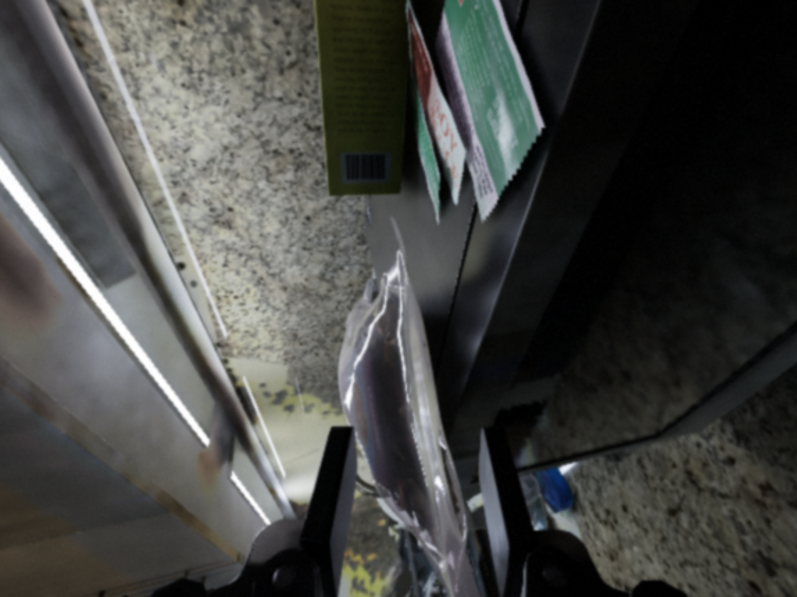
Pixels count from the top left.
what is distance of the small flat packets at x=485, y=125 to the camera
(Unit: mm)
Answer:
119 mm
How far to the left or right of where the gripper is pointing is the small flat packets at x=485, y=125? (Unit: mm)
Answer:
right by 22 mm
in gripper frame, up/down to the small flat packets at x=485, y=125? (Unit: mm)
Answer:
up by 98 mm
